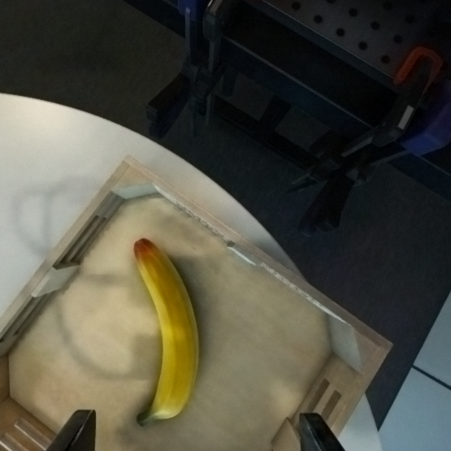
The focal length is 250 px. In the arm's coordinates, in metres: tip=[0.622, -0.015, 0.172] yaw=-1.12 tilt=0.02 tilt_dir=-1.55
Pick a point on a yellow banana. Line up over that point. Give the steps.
Yellow banana: at (170, 303)
Going straight down, the gripper lands at: (196, 304)
Offset right in the image: about -0.025 m
Offset up in the image: about 0.010 m
Image right, in the arm's axes = (cos(yaw), sin(yaw)) = (cos(-1.12), sin(-1.12)) = (0.436, -0.900)
Image up, in the arm's axes = (-sin(yaw), cos(yaw)) = (0.900, 0.436)
Move = offset right * image right + offset up * image up = -0.025 * (0.436, -0.900) + 0.010 * (0.900, 0.436) = (-0.002, 0.027) m
New position = tip + move = (0.622, -0.015) + (-0.002, 0.027) = (0.620, 0.012) m
Distance to move = sqrt((-0.002)^2 + 0.027^2) = 0.027 m
Lined up before moving (within 0.02 m)? 0.027 >= 0.02, so no
